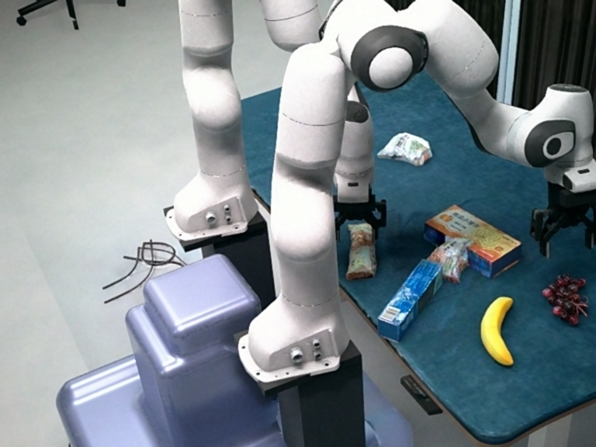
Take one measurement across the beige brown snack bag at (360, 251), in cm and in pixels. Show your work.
Physical size ≈ 5.5 cm
Edge pixels: (350, 251), (374, 252)
Size in the image = √((374 - 350)² + (252 - 251)²) = 24 px
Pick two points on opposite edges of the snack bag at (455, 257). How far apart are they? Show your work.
Physical size ≈ 7.7 cm
Edge pixels: (435, 249), (467, 263)
Size in the image = √((467 - 435)² + (263 - 249)²) = 35 px
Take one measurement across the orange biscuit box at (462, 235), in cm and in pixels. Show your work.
Physical size ≈ 20.8 cm
Edge pixels: (432, 218), (512, 264)
Size in the image = √((512 - 432)² + (264 - 218)²) = 92 px
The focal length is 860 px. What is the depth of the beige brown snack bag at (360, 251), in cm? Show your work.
Distance from the camera = focal length × physical size / size in the image = 860 × 5.5 / 24 = 197.1 cm
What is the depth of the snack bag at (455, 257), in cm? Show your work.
Distance from the camera = focal length × physical size / size in the image = 860 × 7.7 / 35 = 189.2 cm
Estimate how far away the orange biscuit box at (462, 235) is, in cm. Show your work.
Distance from the camera = focal length × physical size / size in the image = 860 × 20.8 / 92 = 194.4 cm
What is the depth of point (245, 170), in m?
2.012
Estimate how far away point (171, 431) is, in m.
1.882
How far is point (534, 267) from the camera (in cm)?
186.7
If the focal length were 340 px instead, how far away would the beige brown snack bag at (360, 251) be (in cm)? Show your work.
Distance from the camera = focal length × physical size / size in the image = 340 × 5.5 / 24 = 77.9 cm
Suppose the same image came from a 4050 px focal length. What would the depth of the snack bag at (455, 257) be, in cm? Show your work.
Distance from the camera = focal length × physical size / size in the image = 4050 × 7.7 / 35 = 891.0 cm
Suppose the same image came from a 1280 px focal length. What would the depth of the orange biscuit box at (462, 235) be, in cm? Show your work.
Distance from the camera = focal length × physical size / size in the image = 1280 × 20.8 / 92 = 289.4 cm
